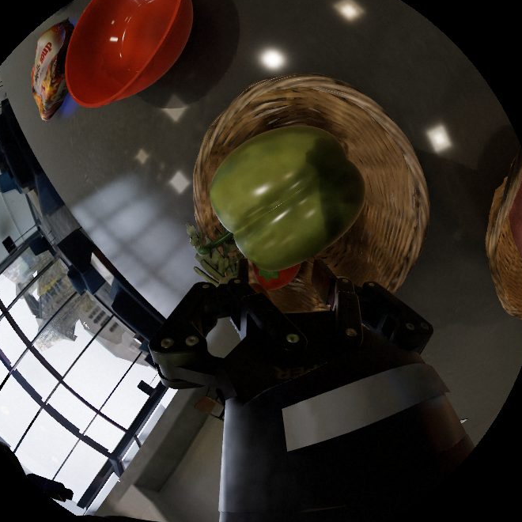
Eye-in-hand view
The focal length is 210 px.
- pixel <199, 54> forward offset from fingertips along the gripper's pointing direction (inches): 0.4
- pixel <121, 145> or pixel <83, 183> nearest fingertips: pixel <121, 145>
- in-plane offset from the gripper axis to pixel <199, 54> (inches): left: 2.6 / up: 7.3
